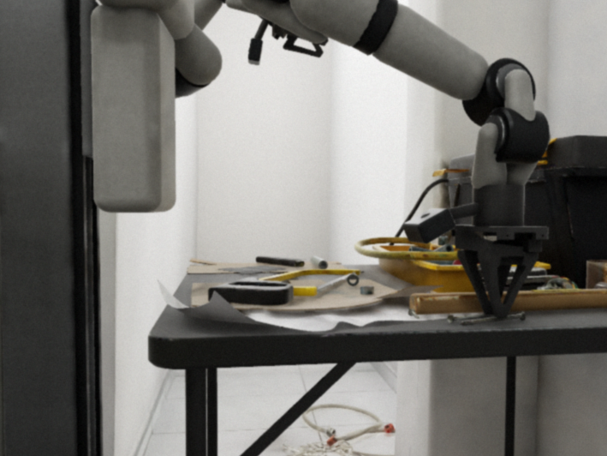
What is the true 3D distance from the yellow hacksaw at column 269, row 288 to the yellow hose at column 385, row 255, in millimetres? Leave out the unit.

326

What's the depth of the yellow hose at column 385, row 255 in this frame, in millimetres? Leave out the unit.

1079

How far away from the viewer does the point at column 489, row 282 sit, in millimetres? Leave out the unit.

679

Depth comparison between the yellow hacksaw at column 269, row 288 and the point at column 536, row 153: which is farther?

yellow hacksaw at column 269, row 288

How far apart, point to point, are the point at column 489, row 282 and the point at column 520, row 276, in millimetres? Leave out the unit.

38

